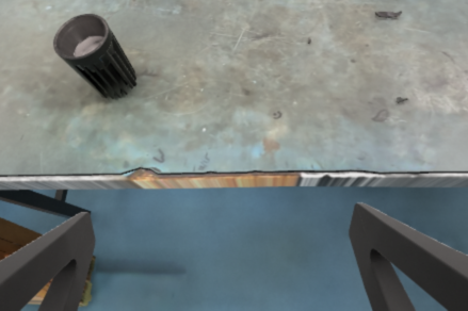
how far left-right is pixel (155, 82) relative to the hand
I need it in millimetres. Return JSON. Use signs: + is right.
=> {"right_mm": -65}
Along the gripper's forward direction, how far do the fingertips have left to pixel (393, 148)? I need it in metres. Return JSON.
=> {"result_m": 0.146}
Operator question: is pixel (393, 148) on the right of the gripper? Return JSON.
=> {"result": true}
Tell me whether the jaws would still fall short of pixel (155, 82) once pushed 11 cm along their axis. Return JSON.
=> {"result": true}
